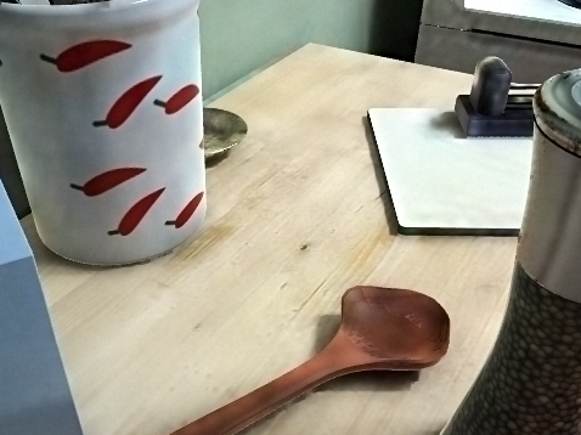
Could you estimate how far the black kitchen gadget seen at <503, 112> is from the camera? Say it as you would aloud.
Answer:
five hundred eighty-one millimetres
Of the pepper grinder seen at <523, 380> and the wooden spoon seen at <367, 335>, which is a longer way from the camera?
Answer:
the wooden spoon
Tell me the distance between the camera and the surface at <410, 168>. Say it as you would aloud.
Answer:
five hundred thirty-six millimetres
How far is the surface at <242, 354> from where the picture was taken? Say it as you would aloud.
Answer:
three hundred sixty-eight millimetres
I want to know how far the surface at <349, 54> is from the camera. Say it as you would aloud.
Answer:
seven hundred seventy-one millimetres
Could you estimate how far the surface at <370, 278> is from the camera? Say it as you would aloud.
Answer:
four hundred thirty millimetres
